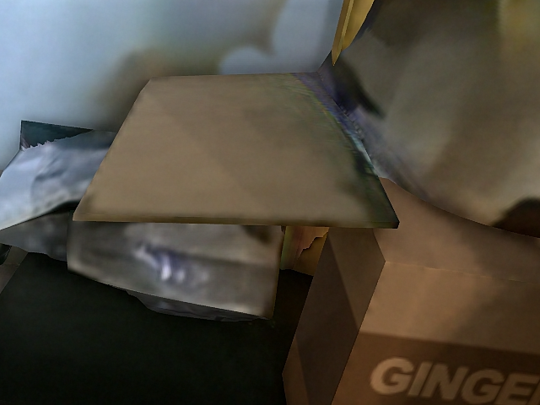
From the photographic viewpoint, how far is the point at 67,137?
30.8cm

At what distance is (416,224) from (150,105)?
112 millimetres

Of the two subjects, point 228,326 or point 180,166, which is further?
point 228,326

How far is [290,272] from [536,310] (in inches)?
5.66

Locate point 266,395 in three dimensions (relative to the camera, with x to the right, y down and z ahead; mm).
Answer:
(-1, 68, 248)

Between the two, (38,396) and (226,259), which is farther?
(226,259)

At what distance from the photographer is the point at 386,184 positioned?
0.715 ft

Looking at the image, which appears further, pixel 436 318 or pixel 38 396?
pixel 38 396

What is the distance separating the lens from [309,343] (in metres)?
0.231

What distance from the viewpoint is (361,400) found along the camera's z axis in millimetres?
201

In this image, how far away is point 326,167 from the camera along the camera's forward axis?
20.7 centimetres

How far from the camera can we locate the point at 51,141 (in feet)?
1.015

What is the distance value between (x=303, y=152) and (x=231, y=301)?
66 millimetres

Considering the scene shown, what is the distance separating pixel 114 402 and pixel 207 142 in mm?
90

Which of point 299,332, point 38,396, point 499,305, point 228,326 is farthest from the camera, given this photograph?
point 228,326

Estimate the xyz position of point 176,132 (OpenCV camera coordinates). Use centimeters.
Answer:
(-3.1, -2.3, 22.8)

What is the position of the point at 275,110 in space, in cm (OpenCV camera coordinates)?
(0.2, -3.3, 24.9)

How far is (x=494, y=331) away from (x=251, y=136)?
0.094 metres

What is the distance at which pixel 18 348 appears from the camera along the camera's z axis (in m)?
0.239

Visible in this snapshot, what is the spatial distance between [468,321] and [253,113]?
103 mm

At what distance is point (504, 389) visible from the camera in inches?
8.03

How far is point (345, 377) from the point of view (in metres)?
0.196

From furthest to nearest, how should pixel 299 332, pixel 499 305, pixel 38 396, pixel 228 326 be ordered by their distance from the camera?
pixel 228 326 > pixel 299 332 > pixel 38 396 > pixel 499 305
